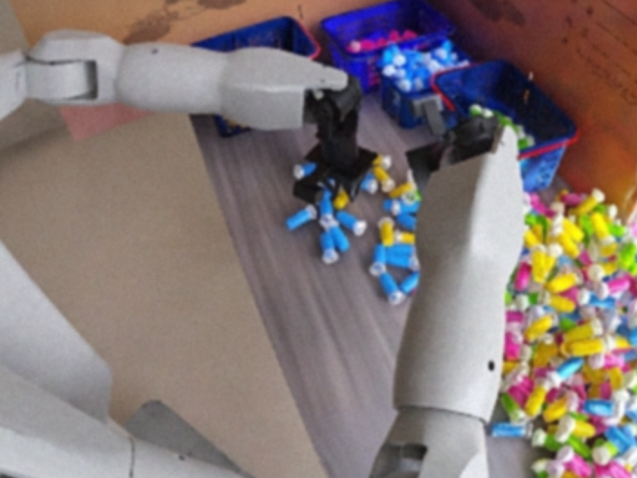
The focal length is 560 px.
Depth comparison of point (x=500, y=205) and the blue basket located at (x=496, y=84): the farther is the blue basket located at (x=496, y=84).
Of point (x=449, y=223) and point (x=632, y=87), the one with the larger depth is point (x=632, y=87).
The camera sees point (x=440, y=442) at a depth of 46 cm.
